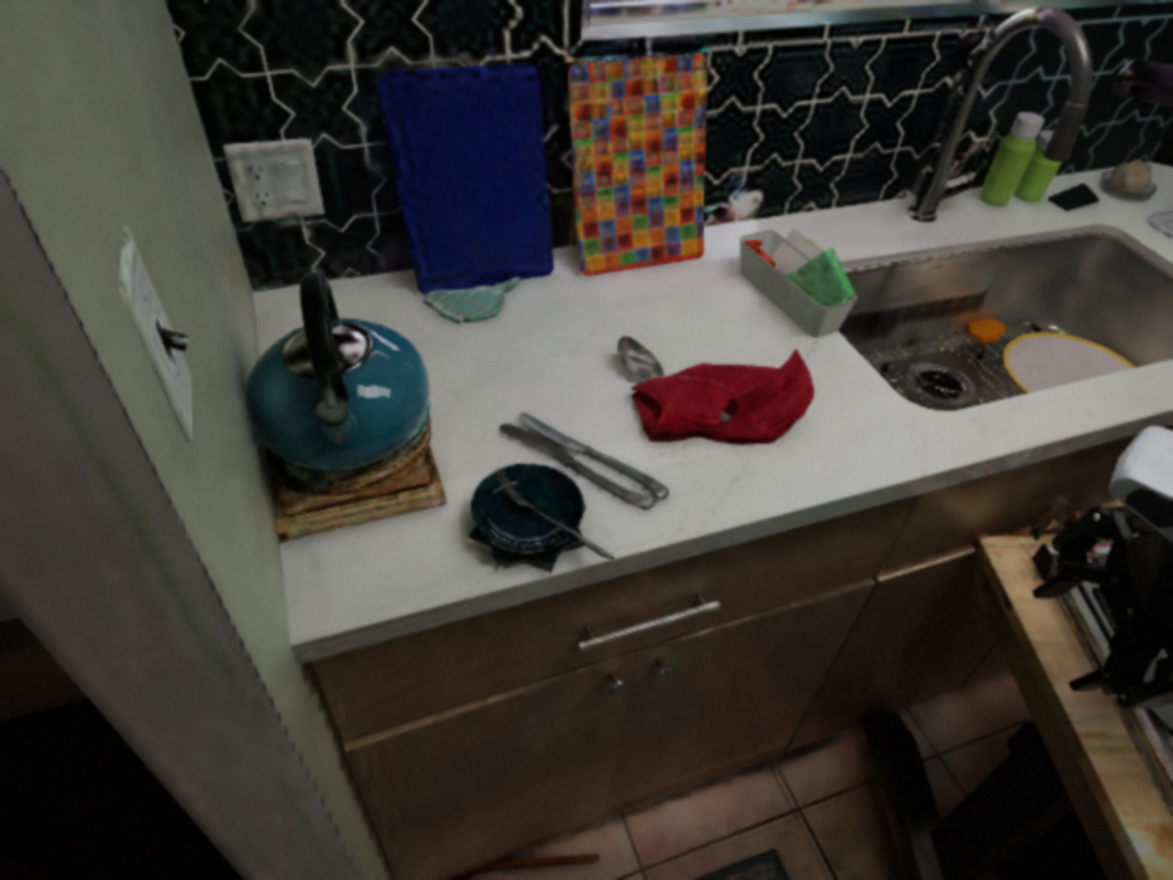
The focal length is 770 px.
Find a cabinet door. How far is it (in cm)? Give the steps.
Location: (426, 796)
Edges: (372, 818), (619, 741)
Span in the image = sqrt((619 - 372)**2 + (818 - 741)**2) = 259 px
Real span ~ 39.5 cm
Distance = focal length * real span / span in the image = 770 * 39.5 / 259 = 117.4 cm
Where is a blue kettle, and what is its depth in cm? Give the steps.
Location: (297, 429)
Edges: (278, 456), (381, 324)
Span in the image = sqrt((381 - 278)**2 + (456 - 324)**2) = 167 px
Real span ~ 18.9 cm
Distance = focal length * real span / span in the image = 770 * 18.9 / 167 = 87.1 cm
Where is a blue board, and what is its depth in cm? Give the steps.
Location: (490, 187)
Edges: (456, 68), (487, 285)
Span in the image = sqrt((487 - 456)**2 + (285 - 68)**2) = 219 px
Real span ~ 31.9 cm
Distance = focal length * real span / span in the image = 770 * 31.9 / 219 = 112.2 cm
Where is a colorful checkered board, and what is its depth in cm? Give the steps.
Location: (662, 162)
Edges: (636, 59), (647, 267)
Span in the image = sqrt((647 - 636)**2 + (267 - 59)**2) = 208 px
Real span ~ 31.9 cm
Distance = focal length * real span / span in the image = 770 * 31.9 / 208 = 118.1 cm
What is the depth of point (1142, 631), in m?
0.559
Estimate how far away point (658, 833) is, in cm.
153.2
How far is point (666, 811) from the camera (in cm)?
156.3
